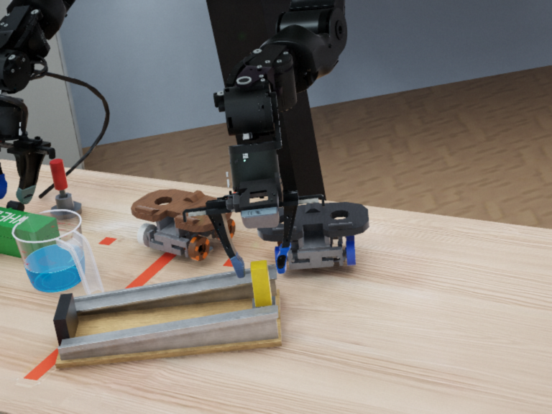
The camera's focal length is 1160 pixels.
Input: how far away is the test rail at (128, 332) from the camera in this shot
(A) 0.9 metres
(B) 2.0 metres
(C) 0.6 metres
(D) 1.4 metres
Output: D
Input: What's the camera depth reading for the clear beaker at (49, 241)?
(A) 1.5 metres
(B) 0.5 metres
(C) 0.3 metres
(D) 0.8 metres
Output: A
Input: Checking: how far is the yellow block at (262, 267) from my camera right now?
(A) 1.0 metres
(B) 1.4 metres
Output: B
